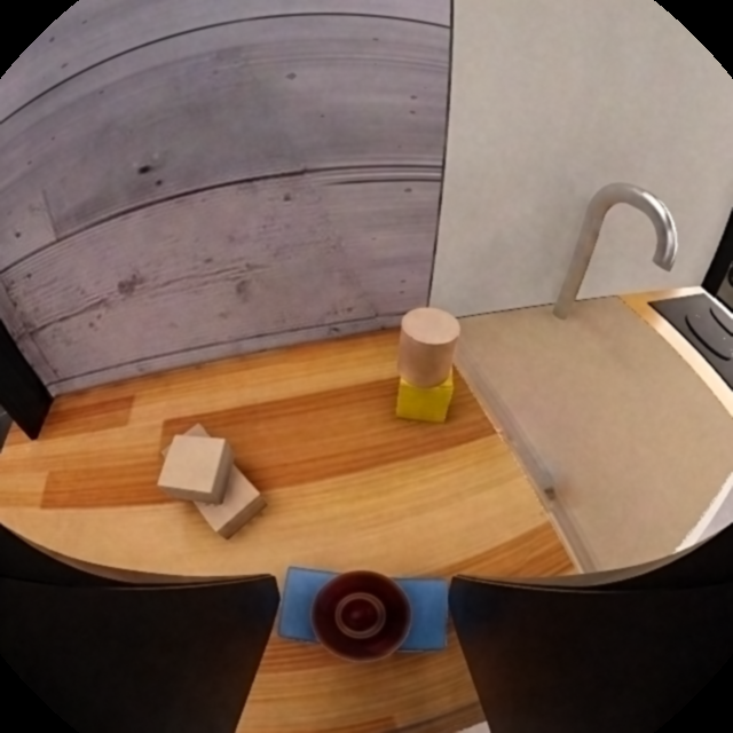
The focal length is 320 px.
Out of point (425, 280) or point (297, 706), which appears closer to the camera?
point (297, 706)

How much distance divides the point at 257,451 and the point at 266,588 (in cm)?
10.1

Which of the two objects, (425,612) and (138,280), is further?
(138,280)

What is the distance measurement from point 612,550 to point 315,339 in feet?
0.757

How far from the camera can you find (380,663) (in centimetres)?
9.0

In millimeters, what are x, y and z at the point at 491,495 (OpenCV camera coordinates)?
(63, 65, 144)

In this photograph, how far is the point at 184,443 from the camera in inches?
5.22

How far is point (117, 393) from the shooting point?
19.0 cm

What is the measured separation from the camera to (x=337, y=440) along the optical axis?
0.557ft

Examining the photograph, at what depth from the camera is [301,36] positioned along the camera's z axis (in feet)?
0.302

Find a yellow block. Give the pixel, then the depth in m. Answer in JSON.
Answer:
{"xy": [415, 402], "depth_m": 0.168}

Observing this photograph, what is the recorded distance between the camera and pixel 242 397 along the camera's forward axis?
0.624 feet

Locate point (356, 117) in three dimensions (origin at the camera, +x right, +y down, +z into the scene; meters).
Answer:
(-0.005, -0.128, 0.131)

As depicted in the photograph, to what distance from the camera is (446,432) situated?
0.173 m

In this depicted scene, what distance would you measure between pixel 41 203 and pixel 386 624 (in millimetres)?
249

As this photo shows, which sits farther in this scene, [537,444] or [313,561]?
[537,444]

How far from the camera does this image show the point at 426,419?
17.6 centimetres

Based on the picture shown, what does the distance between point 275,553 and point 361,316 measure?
0.160 meters

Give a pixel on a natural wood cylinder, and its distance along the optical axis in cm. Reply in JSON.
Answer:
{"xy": [420, 328], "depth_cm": 14.5}

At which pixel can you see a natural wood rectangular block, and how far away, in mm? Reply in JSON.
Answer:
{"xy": [223, 522], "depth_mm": 120}
